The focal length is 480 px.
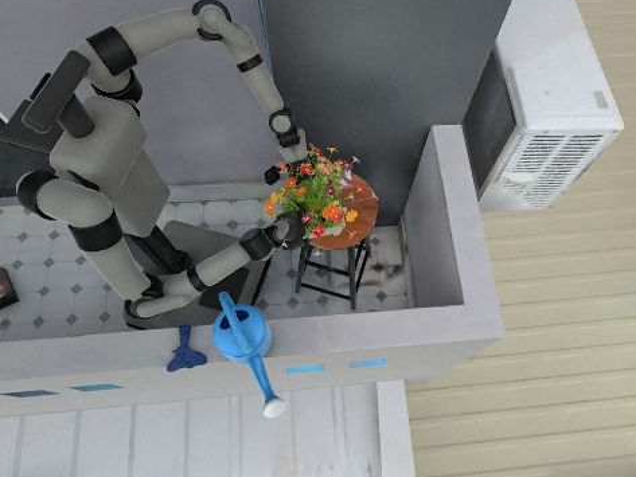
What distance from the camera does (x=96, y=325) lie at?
2203 mm

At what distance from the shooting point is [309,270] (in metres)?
2.27

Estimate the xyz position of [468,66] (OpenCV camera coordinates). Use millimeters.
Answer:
(436, -497, 1336)

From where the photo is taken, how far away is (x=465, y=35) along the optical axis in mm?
1229

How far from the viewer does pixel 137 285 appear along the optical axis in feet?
3.66

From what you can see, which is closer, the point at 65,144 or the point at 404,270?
the point at 65,144

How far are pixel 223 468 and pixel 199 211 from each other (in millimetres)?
1156

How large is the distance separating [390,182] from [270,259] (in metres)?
0.66

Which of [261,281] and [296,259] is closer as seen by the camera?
[261,281]

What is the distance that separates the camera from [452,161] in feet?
5.04

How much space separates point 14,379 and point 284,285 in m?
1.13

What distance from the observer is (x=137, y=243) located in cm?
163.2

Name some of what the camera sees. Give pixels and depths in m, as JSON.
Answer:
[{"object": "potted flowers", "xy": [326, 211], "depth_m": 1.317}, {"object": "dark blue cloth", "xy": [201, 359], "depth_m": 1.311}, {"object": "blue watering can", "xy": [237, 333], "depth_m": 1.155}]

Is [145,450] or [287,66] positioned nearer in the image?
[287,66]

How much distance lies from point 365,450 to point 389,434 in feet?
0.40

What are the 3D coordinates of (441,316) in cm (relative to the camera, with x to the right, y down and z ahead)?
(35.4, 22.1, 134.0)

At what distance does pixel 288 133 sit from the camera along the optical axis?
1.29 meters

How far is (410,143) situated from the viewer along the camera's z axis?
1.69 metres
